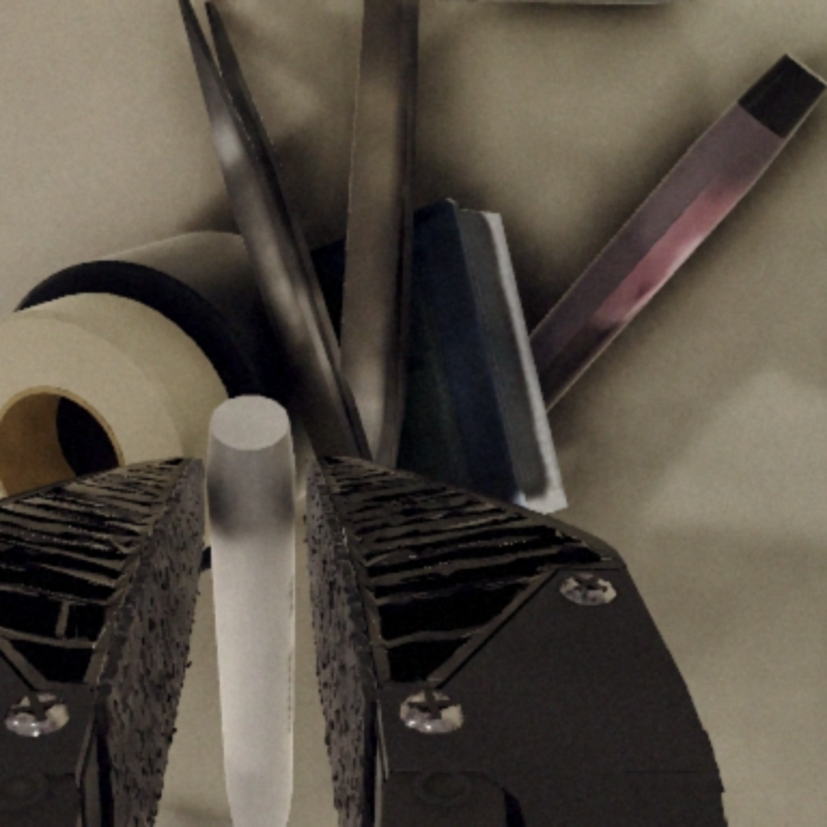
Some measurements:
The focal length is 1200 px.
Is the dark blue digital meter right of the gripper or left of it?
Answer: right
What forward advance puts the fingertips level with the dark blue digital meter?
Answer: 1.9 cm
